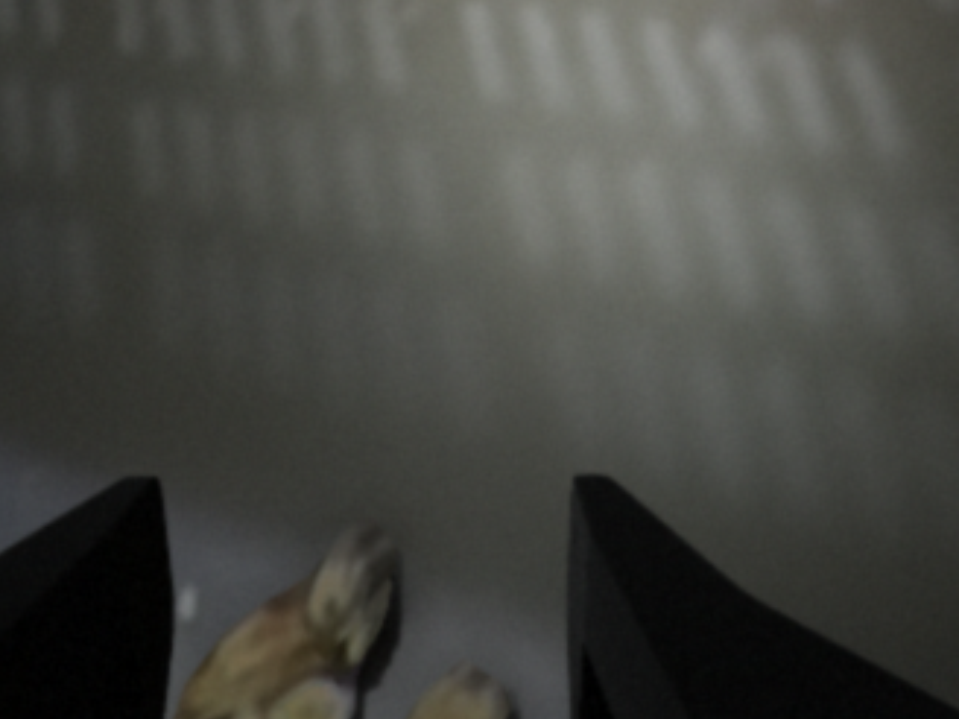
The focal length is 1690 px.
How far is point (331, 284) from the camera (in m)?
0.306
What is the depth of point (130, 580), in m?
0.118
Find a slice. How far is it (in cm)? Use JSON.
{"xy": [349, 574], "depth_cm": 27.9}
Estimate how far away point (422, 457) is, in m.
0.288
